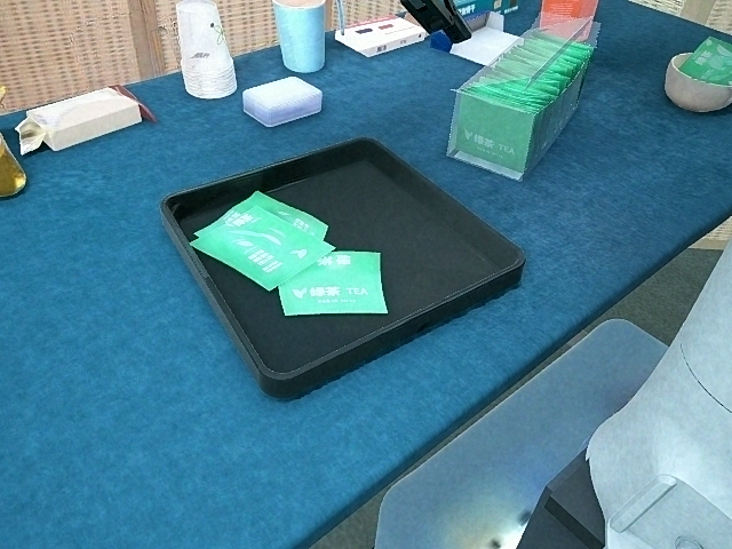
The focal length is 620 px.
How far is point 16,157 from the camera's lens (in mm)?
747

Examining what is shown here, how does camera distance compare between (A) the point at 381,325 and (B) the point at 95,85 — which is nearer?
(A) the point at 381,325

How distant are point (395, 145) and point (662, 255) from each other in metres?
0.348

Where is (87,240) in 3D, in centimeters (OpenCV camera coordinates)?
(-28.6, -3.5, 64.1)

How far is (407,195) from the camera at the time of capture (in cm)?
72.7

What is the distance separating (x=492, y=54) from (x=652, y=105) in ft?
0.873

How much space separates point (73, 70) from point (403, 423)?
1302mm

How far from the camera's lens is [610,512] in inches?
16.73

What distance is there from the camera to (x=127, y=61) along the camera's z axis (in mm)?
1469

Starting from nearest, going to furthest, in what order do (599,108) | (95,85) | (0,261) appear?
(0,261)
(599,108)
(95,85)

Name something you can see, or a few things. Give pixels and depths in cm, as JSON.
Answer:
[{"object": "green packet", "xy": [276, 239], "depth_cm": 63.3}, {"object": "clear box", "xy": [477, 120], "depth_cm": 74.9}, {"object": "black tray", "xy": [384, 201], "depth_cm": 71.5}, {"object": "cream bowl", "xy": [684, 87], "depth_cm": 90.7}, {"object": "white small carton", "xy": [388, 33], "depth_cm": 104.6}]

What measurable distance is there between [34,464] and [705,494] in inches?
17.58

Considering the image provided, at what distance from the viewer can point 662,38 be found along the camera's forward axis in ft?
3.771

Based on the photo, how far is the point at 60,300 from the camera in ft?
1.893

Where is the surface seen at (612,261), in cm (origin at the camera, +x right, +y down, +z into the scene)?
(26.1, -1.4, 66.3)

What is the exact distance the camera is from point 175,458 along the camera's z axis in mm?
464

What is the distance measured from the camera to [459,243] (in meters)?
0.667

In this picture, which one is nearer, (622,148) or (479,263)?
(479,263)
